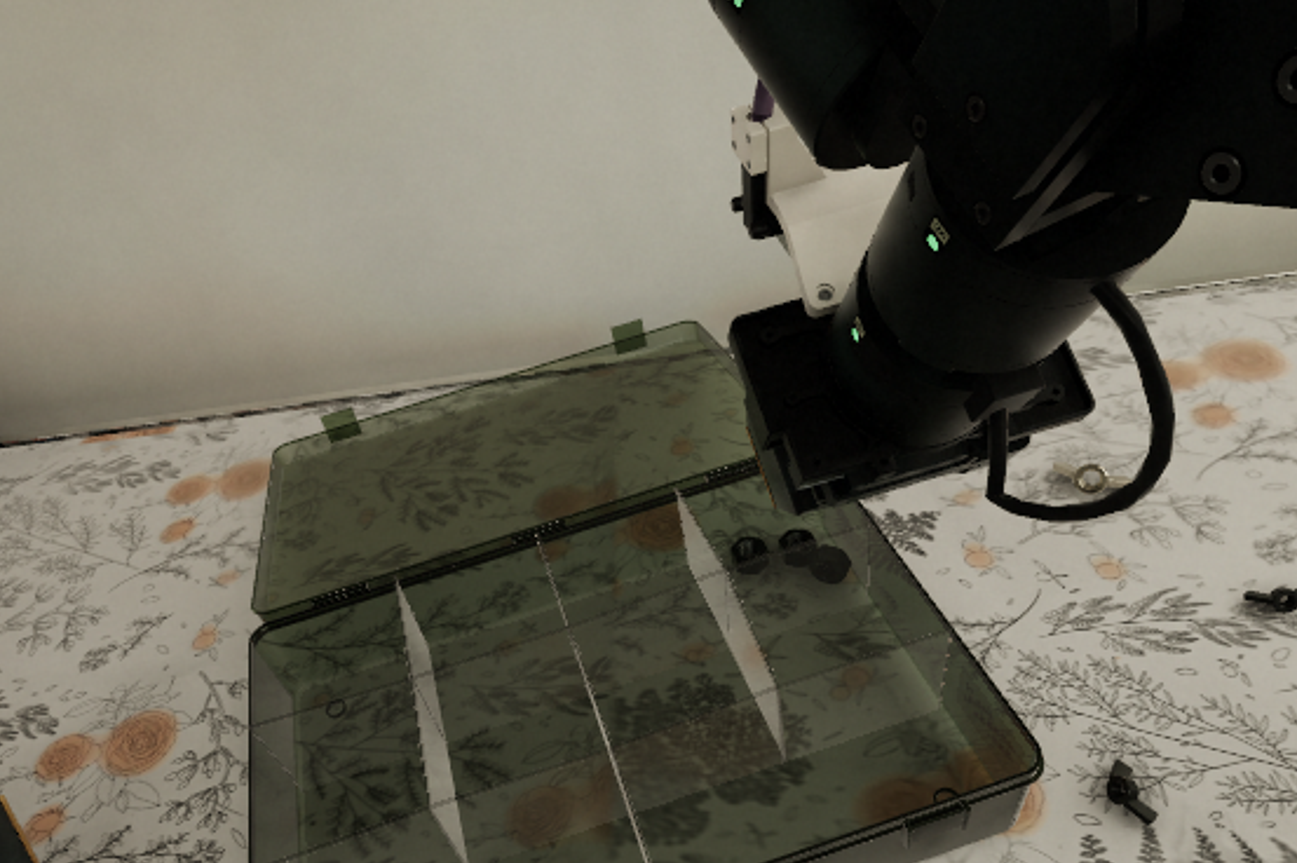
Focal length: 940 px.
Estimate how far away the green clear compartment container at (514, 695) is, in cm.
43.1
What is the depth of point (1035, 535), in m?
0.474
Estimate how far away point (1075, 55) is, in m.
0.137
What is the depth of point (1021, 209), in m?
0.166
